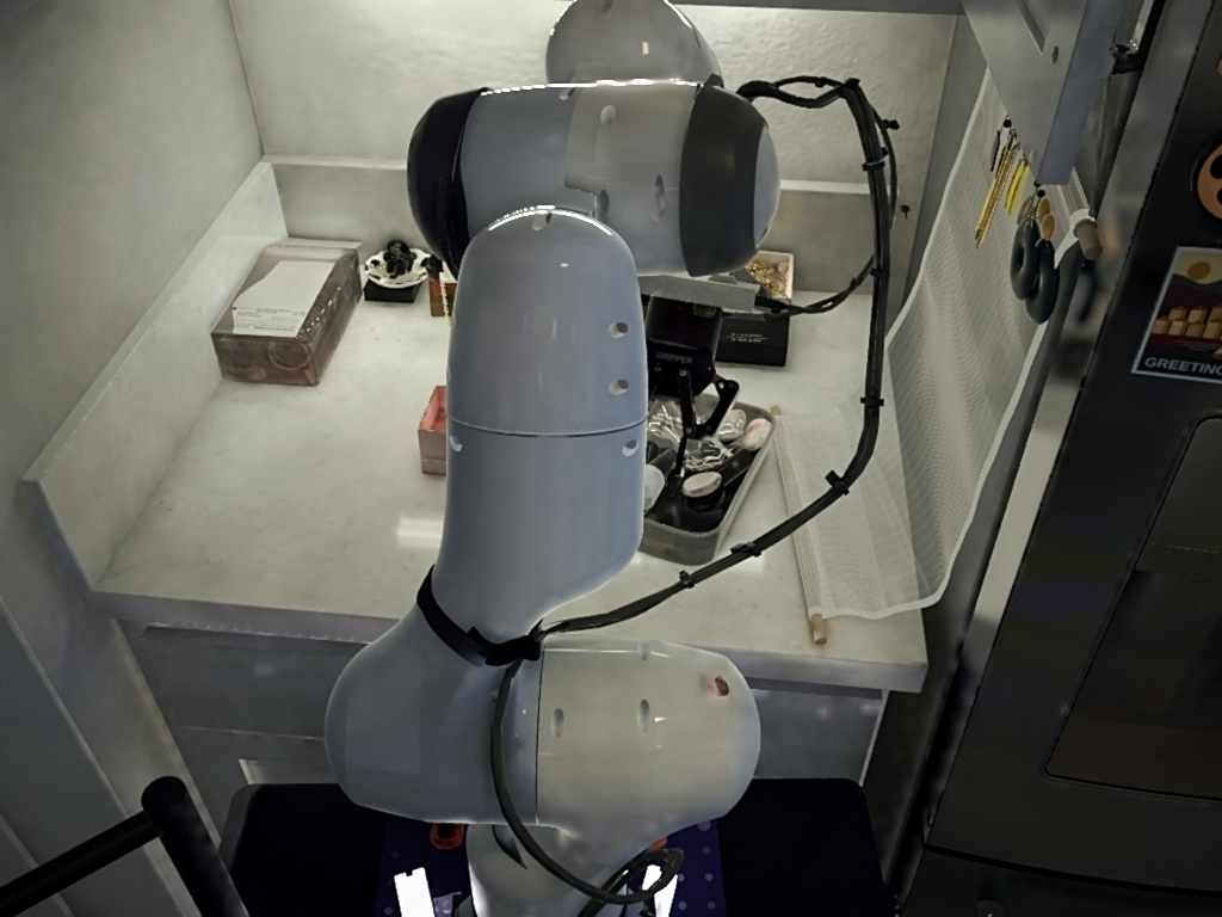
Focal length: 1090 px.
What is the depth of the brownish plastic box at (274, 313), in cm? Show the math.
Physical size ≈ 15.8 cm
Opposite edges: (225, 310), (350, 318)
Size in pixels = √((350 - 225)² + (318 - 310)²) = 125 px
Depth = focal length · physical size / size in pixels = 1090 · 15.8 / 125 = 137.8 cm
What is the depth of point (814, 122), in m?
1.358
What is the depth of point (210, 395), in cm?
132.3
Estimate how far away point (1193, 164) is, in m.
0.590
